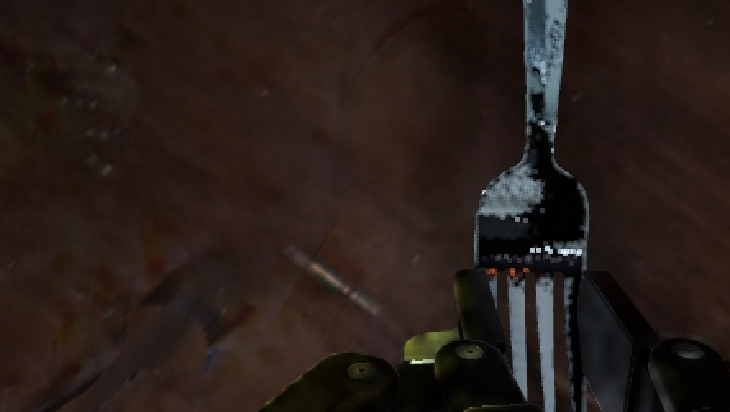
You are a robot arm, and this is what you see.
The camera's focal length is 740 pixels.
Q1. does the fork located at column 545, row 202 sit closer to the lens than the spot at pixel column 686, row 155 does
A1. Yes

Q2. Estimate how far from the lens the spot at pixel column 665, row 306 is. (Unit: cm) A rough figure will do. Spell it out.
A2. Twenty-three centimetres

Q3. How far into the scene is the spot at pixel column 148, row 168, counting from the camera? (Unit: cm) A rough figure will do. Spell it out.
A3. Twenty-five centimetres

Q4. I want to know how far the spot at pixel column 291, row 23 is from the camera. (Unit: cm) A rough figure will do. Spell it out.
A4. Twenty-three centimetres

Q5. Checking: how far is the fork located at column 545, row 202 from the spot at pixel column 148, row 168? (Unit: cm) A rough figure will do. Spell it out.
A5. Fourteen centimetres

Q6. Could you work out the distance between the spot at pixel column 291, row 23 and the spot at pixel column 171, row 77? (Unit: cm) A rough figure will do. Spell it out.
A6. Four centimetres

